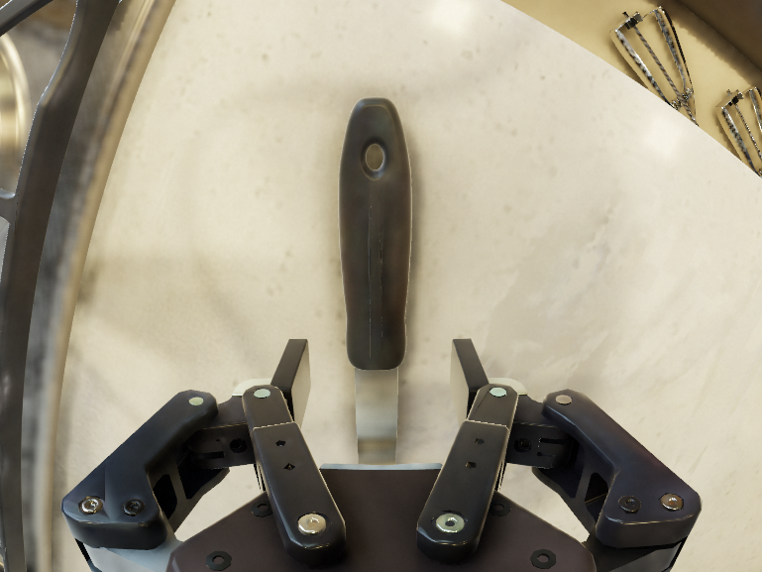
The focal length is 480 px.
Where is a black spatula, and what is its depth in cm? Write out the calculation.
Location: (381, 309)
Opposite edges: (342, 281), (409, 281)
Apparent size = 409 - 342 = 67 px
Real size ~ 2.9 cm
Depth = focal length * real size / apparent size = 480 * 2.9 / 67 = 20.8 cm
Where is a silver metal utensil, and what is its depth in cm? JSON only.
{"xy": [721, 113], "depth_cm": 37.5}
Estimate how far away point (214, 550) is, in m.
0.08
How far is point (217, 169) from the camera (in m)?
0.21
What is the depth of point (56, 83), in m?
0.16
